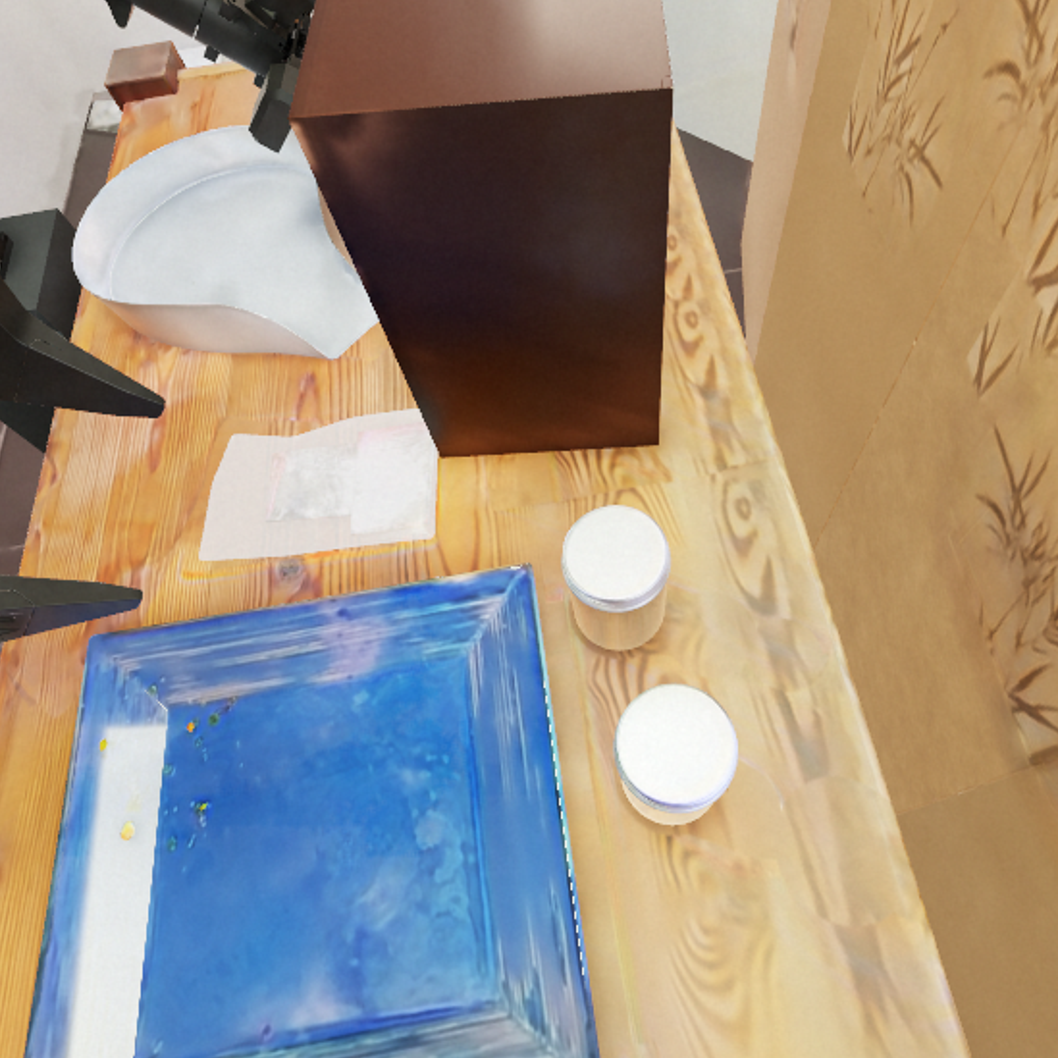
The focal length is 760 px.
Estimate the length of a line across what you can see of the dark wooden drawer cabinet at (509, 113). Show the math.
Physical size ≈ 17.4 cm
Edges: (289, 113), (672, 113)
Size in the image = 672 - 289 = 383 px
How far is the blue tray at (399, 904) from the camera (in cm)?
44.6
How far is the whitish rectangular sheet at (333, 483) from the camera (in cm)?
60.5
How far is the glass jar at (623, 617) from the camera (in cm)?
50.4
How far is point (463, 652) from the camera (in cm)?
52.0
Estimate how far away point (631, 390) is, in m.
0.534
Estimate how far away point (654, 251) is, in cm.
42.1
